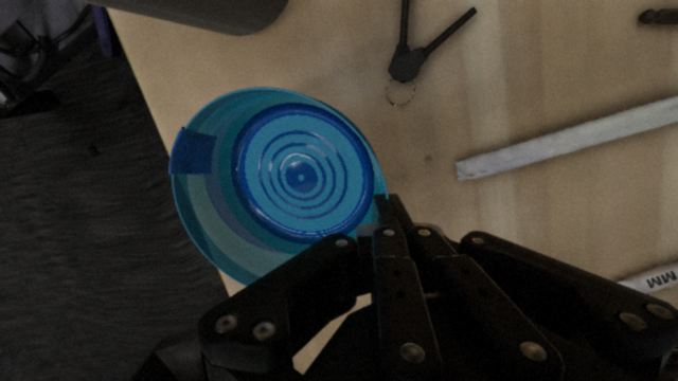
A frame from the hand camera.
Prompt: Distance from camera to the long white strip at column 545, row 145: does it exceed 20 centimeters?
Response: yes

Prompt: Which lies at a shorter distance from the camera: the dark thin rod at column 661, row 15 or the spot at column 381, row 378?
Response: spot at column 381, row 378

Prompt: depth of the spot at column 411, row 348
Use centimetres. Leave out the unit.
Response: 6.8

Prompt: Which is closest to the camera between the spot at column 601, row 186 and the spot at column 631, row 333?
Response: spot at column 631, row 333

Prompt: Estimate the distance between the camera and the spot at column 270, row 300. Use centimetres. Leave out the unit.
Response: 8.8

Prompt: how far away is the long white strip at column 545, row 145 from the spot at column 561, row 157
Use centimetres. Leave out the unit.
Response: 2.8

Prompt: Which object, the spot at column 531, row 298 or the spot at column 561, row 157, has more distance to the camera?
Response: spot at column 561, row 157

